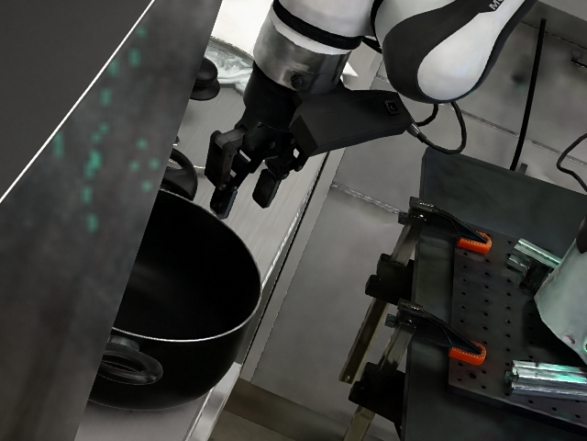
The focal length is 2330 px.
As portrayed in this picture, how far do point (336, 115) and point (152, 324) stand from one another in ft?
1.066

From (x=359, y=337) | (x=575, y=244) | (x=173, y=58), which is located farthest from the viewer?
(x=359, y=337)

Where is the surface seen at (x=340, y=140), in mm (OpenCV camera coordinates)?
(44, -74, 2153)

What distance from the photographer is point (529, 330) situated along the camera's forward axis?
2.459 m

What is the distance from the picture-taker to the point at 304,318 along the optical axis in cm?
358.9

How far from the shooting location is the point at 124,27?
3.669 feet

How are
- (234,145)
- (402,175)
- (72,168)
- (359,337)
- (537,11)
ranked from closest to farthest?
(72,168) → (234,145) → (359,337) → (537,11) → (402,175)

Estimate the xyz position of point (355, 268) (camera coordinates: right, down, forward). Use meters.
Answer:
(0.093, 0.073, 3.520)

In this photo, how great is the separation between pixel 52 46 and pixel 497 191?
1635 mm

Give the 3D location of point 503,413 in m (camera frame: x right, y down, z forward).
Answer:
(0.211, 0.194, 2.345)

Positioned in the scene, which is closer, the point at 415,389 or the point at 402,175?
the point at 415,389

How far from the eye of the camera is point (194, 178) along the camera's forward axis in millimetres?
2386

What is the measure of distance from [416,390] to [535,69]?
956mm

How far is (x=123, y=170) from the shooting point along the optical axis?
129.4 cm

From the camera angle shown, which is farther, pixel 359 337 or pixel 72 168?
pixel 359 337

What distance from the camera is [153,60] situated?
122.9cm

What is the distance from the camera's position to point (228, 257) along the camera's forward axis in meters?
2.342

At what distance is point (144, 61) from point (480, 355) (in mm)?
1229

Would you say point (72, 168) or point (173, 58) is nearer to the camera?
point (72, 168)

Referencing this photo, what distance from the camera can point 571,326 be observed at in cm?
238.8

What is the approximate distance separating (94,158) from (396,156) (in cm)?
225.4

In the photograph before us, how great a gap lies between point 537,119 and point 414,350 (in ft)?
3.279

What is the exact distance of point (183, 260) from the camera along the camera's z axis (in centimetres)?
238.2
